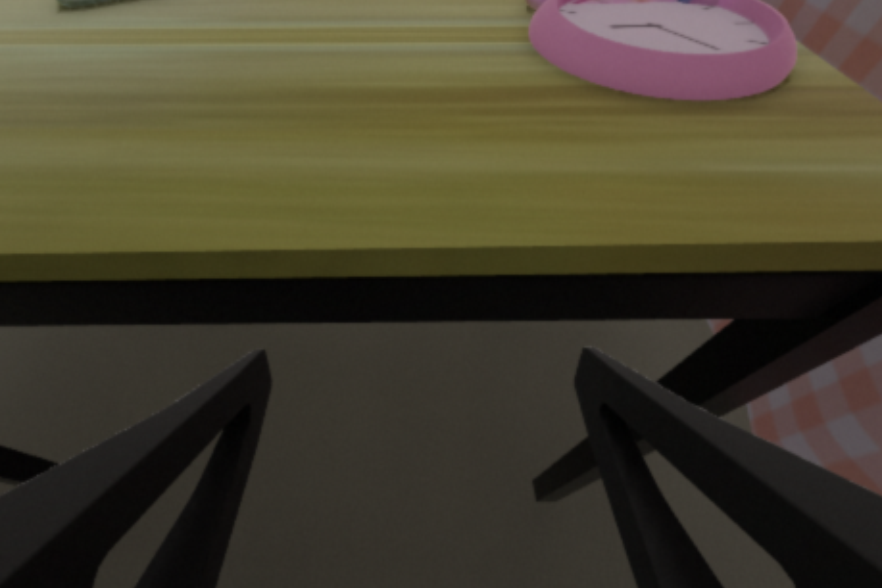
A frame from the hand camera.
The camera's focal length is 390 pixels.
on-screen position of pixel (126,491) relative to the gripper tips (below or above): below
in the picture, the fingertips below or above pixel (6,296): below
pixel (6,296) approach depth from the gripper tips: 83 mm
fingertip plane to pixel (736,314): 96 mm
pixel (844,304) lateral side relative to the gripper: right
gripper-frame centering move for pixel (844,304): 227 mm right / 40 mm down
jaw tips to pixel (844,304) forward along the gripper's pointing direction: 89 mm
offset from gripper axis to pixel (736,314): 180 mm right / 52 mm down
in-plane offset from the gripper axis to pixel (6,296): 218 mm left / 37 mm down
